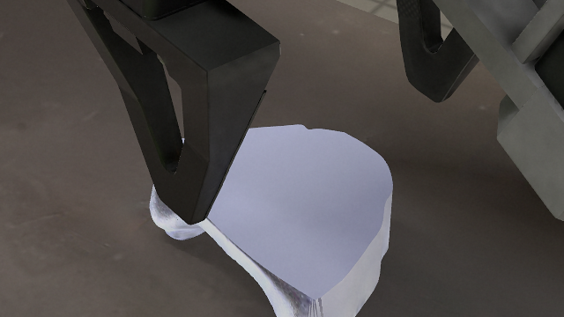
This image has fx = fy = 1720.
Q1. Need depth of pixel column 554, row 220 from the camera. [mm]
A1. The distance from the camera to pixel column 554, row 220 is 510 mm.

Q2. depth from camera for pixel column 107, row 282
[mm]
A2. From where the picture was taken, pixel column 107, row 282 is about 480 mm away.

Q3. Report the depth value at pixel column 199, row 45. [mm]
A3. Pixel column 199, row 45 lies at roughly 372 mm from the camera.

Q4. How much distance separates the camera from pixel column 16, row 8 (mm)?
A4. From the lens, pixel column 16, row 8 is about 592 mm away.

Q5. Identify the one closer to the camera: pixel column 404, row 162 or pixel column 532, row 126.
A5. Of the two, pixel column 404, row 162 and pixel column 532, row 126, the one nearest the camera is pixel column 532, row 126.

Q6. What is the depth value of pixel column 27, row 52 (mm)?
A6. In this image, the depth of pixel column 27, row 52 is roughly 571 mm.

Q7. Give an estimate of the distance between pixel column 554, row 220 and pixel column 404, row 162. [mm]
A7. As the crow flies, pixel column 554, row 220 to pixel column 404, row 162 is 51 mm.

